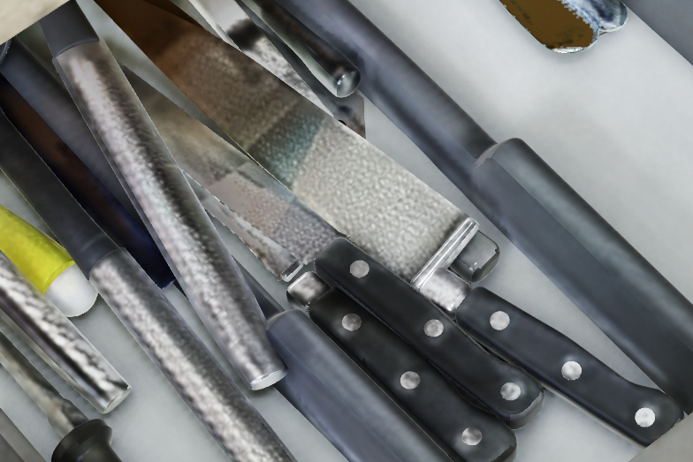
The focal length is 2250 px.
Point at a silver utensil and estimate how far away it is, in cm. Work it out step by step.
Location: (84, 244)
Endpoints: (153, 362), (193, 330)
Span in the image = √((193 − 153)² + (362 − 330)²) = 51 px
True span ≈ 1.9 cm
Distance = focal length × true span ÷ span in the image = 2250 × 1.9 ÷ 51 = 83.8 cm
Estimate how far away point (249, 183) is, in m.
0.899
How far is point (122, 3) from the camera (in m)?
0.908
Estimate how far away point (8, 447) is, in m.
0.814
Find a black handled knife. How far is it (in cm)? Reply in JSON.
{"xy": [300, 156], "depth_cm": 89.1}
